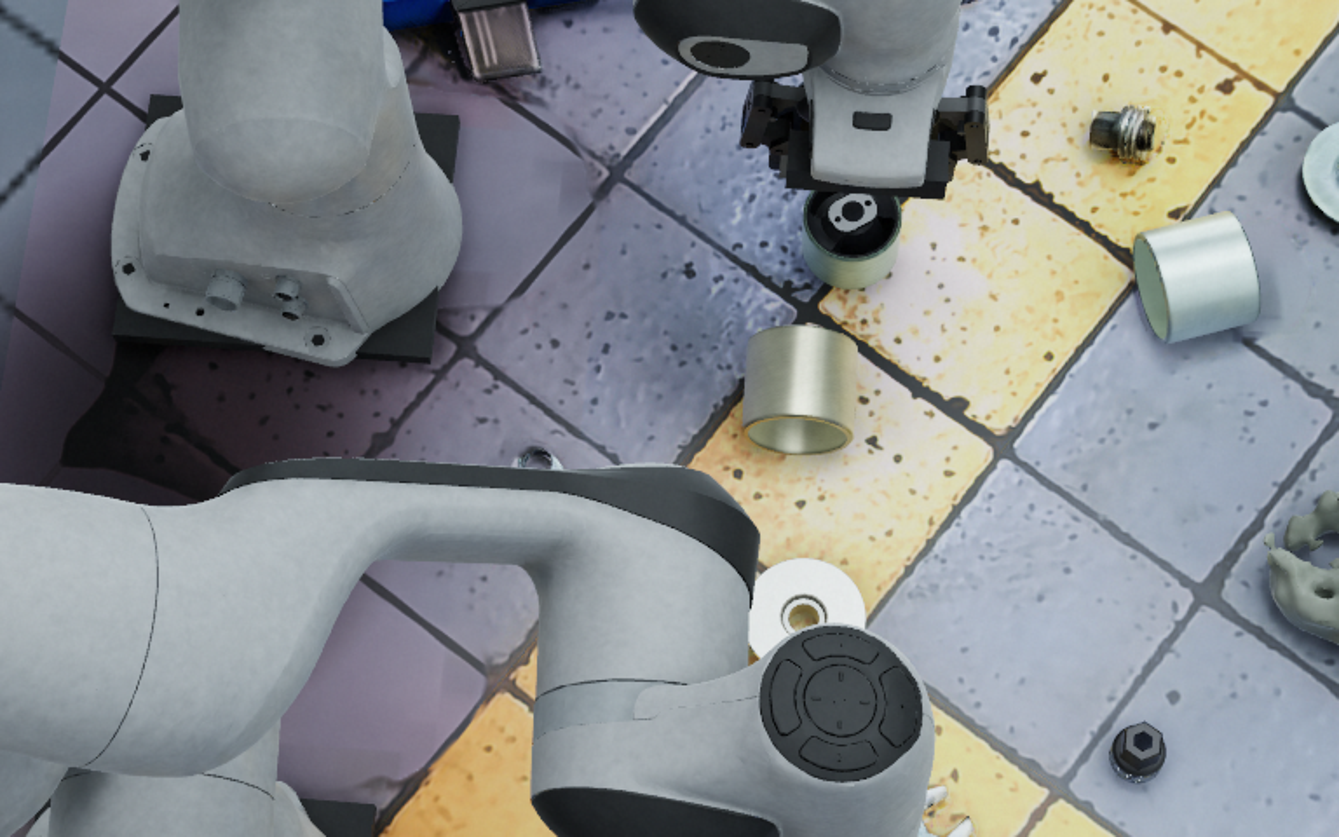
What distance separates the large silver sleeve located at (x=1195, y=278) from the camera? Answer in a sentence. From the viewpoint of this photo, the large silver sleeve located at (x=1195, y=278) is 200 cm away.
Tell me how far into the scene the black hex fitting located at (x=1128, y=771) sits, measured from the camera. Answer in a sentence. Relative to the camera, the black hex fitting located at (x=1128, y=771) sits at a depth of 194 cm.
gripper aperture needed for the black hex fitting located at (x=1128, y=771)? Answer in a sentence. To fit around the black hex fitting located at (x=1128, y=771), the fingers should spread 3 cm.
How far does the metal sleeve located at (x=788, y=419) lie from the point of view of this shot? Answer in a sentence. Looking through the camera, the metal sleeve located at (x=788, y=419) is about 204 cm away.
I'm curious how wide the metal sleeve located at (x=788, y=419) is. Answer in a sentence. The width of the metal sleeve located at (x=788, y=419) is 7 cm.
